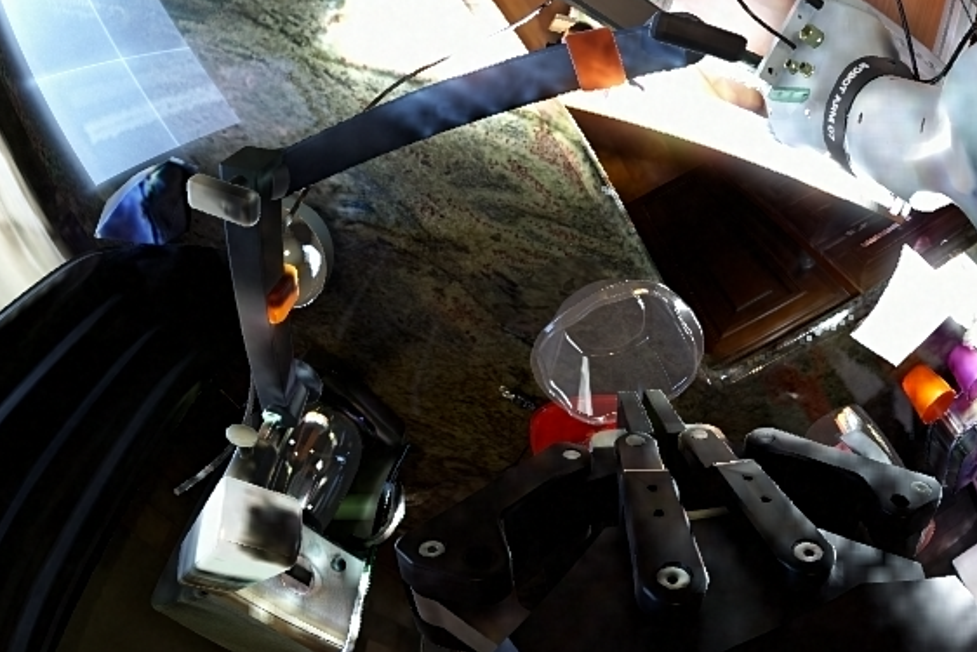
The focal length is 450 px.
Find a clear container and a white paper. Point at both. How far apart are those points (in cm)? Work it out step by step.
Clear container: at (576, 346), depth ≈ 54.8 cm
White paper: at (896, 331), depth ≈ 55.3 cm
Offset across the image ≈ 50.4 cm
Depth offset = 55.3 − 54.8 = 0.5 cm
Distance = √(offset across the image² + depth offset²) = √(50.4² + 0.5²) = 50.4 cm
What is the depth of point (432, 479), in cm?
69.1
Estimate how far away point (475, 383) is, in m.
0.58
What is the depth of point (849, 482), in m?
0.09
